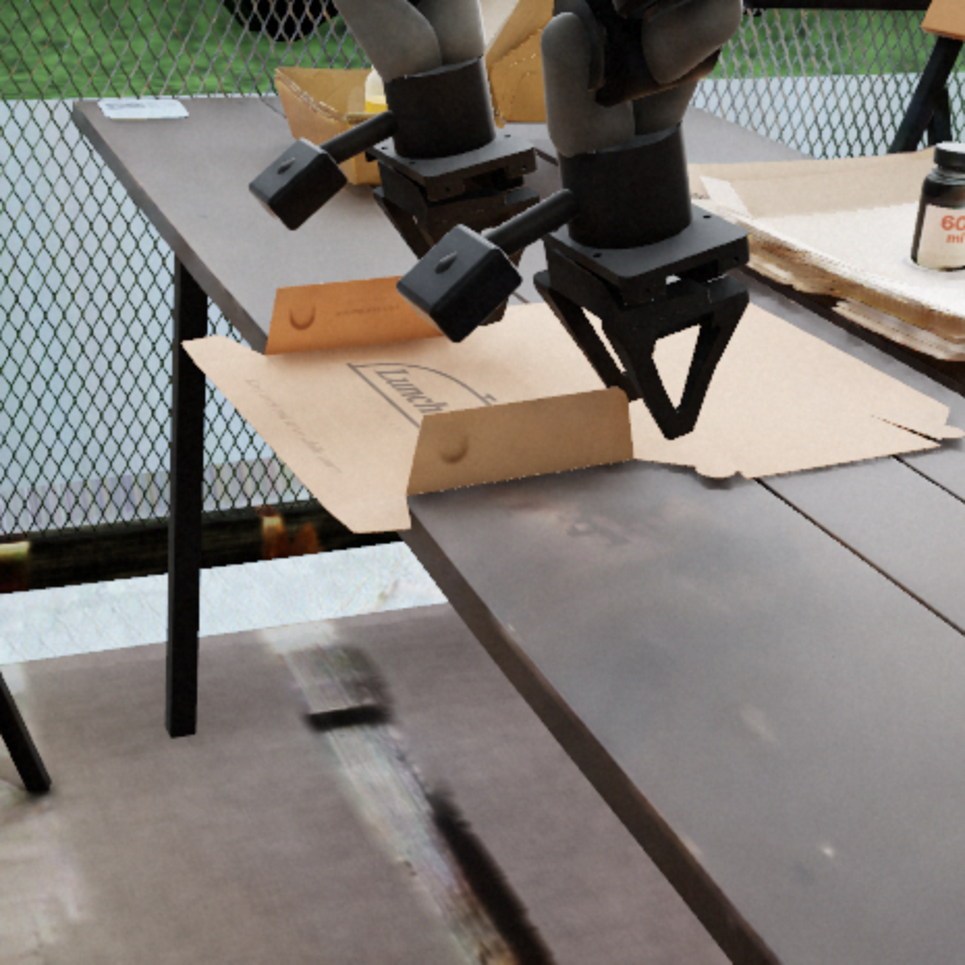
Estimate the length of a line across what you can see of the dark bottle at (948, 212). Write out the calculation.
Actual size ≈ 6.8 cm
Edges: (938, 271), (956, 168)
Apparent size = √((956 − 938)² + (271 − 168)²) = 105 px
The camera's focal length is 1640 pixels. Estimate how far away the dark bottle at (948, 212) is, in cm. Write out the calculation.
Depth = focal length × actual size ÷ apparent size = 1640 × 6.8 ÷ 105 = 106.2 cm
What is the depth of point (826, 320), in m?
1.030
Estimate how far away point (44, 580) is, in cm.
177.8
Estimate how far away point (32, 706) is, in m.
1.781
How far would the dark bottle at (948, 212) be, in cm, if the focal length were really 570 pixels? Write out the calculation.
Depth = focal length × actual size ÷ apparent size = 570 × 6.8 ÷ 105 = 36.9 cm
